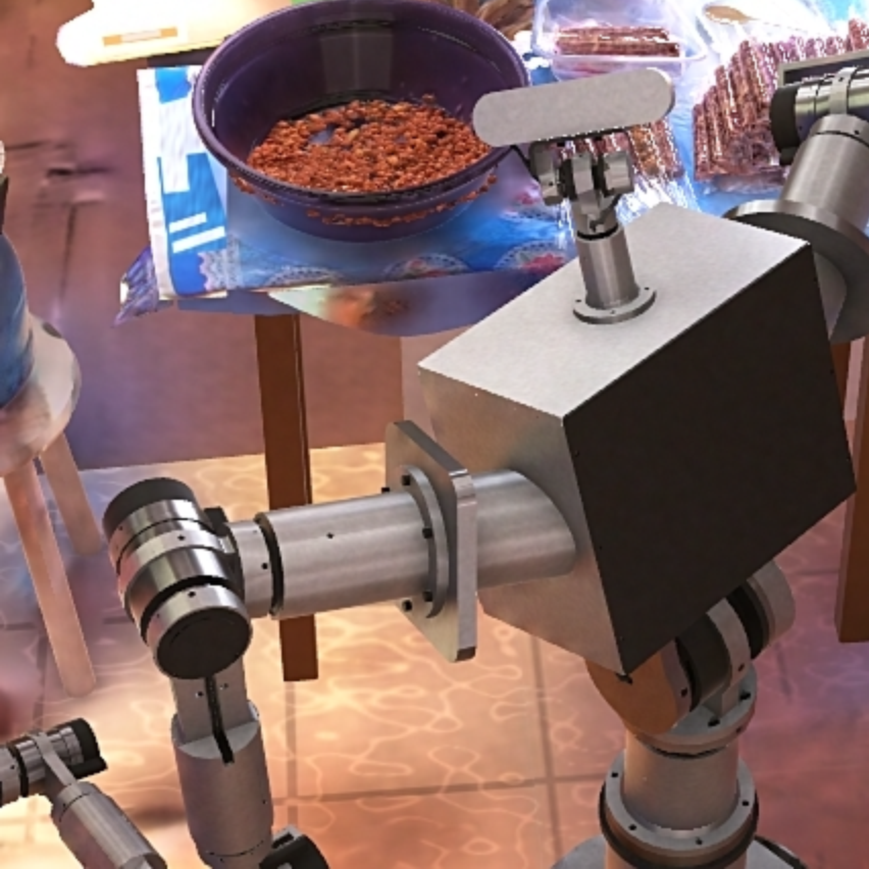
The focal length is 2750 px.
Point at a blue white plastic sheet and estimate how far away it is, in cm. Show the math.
Pixel: (180, 235)
Endpoints: (145, 185), (226, 180)
Size in pixels = √((226 − 145)² + (185 − 180)²) = 81 px
Actual size ≈ 8.3 cm
Distance = focal length × actual size / size in pixels = 2750 × 8.3 / 81 = 281.8 cm
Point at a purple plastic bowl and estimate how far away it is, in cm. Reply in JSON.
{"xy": [417, 37], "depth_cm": 294.1}
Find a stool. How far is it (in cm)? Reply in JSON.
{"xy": [45, 396], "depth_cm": 328.8}
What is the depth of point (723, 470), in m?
2.200
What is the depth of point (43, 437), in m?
3.251
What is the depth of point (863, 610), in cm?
355.6
